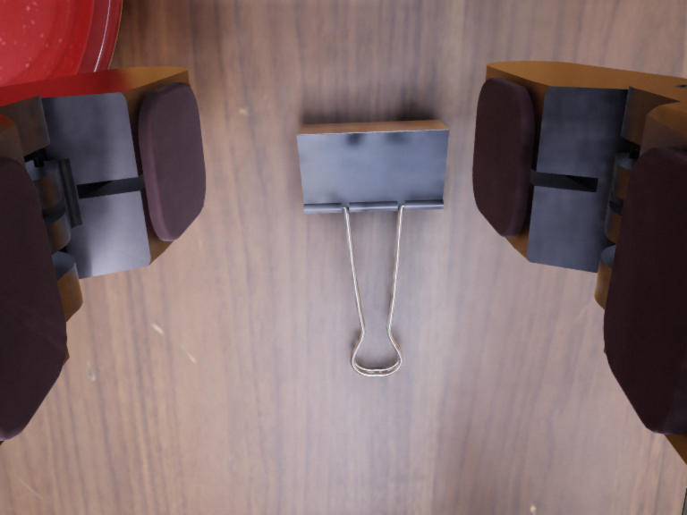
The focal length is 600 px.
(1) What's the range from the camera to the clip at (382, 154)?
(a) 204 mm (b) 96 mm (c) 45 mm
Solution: a
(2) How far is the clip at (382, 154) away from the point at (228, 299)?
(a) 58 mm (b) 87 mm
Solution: b
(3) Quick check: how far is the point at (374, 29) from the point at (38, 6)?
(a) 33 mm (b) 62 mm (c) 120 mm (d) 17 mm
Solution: c
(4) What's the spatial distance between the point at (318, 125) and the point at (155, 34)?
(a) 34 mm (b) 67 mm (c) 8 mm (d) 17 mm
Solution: b
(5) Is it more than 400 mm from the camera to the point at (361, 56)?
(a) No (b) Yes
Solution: a
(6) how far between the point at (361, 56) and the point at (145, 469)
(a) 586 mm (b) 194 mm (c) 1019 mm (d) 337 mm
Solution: b
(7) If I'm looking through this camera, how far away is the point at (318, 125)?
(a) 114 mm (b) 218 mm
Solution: b
